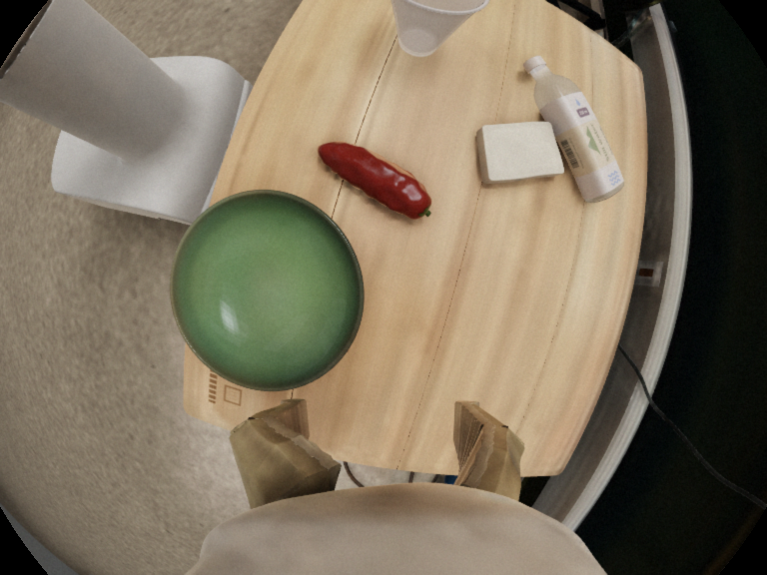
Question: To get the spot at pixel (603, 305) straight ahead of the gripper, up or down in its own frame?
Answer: In the gripper's own frame, the vertical direction toward the spot at pixel (603, 305) is up.

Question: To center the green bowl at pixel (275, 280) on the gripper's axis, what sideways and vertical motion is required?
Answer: The alignment correction needed for the green bowl at pixel (275, 280) in the end effector's frame is 11.6 cm to the left and 8.1 cm up.

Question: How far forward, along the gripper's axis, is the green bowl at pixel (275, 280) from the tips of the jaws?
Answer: Moving straight along its axis, the tool tip reaches the level of the green bowl after 15.1 cm.

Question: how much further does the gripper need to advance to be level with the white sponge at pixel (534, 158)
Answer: The forward distance from the fingertips along the tool axis to the white sponge is 15.7 cm.

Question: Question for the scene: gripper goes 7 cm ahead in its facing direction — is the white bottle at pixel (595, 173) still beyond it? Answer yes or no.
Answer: yes

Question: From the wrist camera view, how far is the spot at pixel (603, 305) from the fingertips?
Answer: The straight-line distance between the gripper tips and the spot at pixel (603, 305) is 39.4 cm.

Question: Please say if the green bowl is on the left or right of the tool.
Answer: In the photo, the green bowl is found to the left of the gripper.

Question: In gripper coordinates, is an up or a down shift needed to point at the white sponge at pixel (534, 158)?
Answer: For pointing at the white sponge at pixel (534, 158), the required vertical shift in the gripper frame is up.

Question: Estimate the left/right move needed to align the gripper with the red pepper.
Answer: The left-right offset of the red pepper with respect to the end effector is 0.6 cm to the left.

